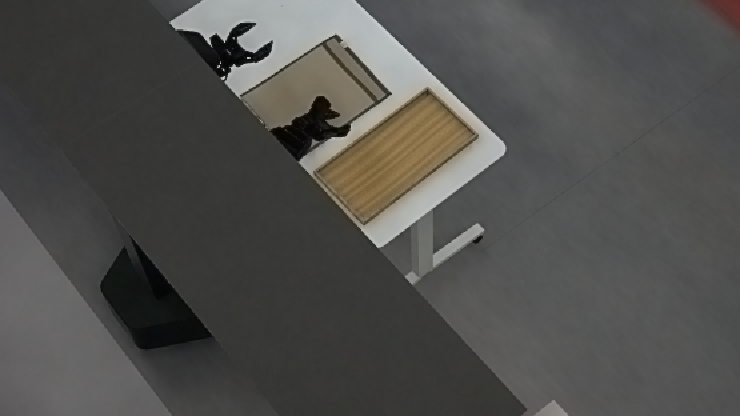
The true length of the wooden tray seen at (362, 175), not its pixel size, is 0.48m.
